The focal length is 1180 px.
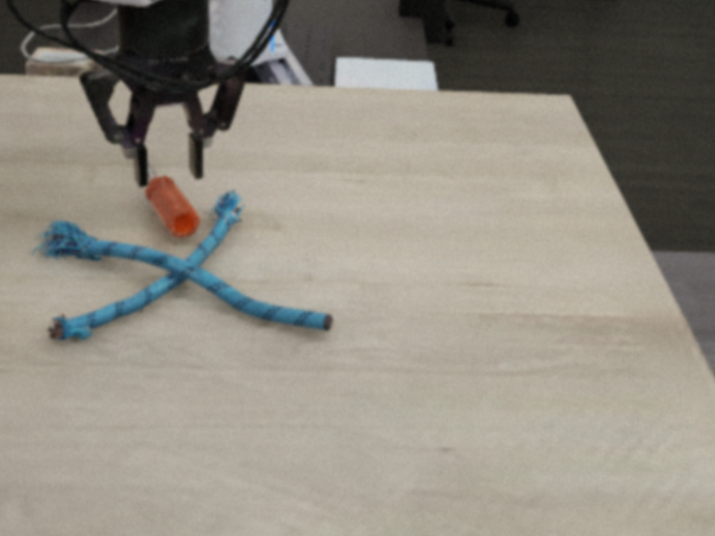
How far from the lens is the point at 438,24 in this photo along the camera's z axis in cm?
206.5

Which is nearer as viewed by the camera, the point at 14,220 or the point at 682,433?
the point at 682,433

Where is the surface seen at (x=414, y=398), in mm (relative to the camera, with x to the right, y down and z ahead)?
(41, 92, 833)

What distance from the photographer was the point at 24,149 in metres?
1.165

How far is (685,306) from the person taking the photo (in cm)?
264.5

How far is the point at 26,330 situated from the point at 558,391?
0.398m

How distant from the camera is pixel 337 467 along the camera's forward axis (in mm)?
763

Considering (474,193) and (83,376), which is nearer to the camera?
(83,376)

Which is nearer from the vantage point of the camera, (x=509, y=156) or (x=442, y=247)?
(x=442, y=247)

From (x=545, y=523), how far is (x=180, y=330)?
1.054ft

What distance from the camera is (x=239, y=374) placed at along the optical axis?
2.782 feet

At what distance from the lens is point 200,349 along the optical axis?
0.874m

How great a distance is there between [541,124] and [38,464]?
73.2 centimetres

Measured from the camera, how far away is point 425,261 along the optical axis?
1.008 metres

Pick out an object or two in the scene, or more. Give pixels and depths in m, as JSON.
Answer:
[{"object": "blue rope", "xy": [65, 332], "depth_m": 0.868}, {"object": "orange screwdriver", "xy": [174, 205], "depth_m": 0.997}]

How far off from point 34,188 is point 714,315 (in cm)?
188.8

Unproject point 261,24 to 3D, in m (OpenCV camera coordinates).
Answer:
(-0.131, -0.331, 1.599)

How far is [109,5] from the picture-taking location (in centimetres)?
202.9
